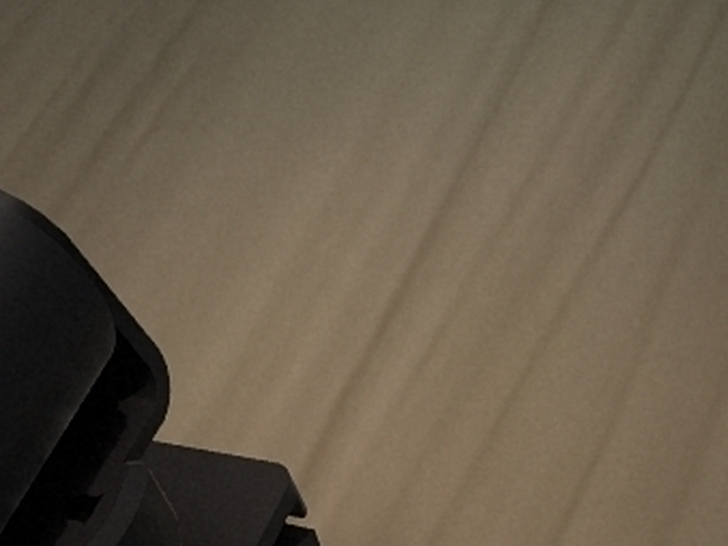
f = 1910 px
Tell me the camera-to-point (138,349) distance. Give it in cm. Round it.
Roughly 39 centimeters
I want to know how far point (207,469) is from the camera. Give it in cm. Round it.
Roughly 44 centimeters
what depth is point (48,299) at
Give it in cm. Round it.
Roughly 36 centimeters
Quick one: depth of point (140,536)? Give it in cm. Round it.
Roughly 37 centimeters
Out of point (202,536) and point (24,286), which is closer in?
Point (24,286)
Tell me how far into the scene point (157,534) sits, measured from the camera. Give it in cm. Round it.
Roughly 38 centimeters
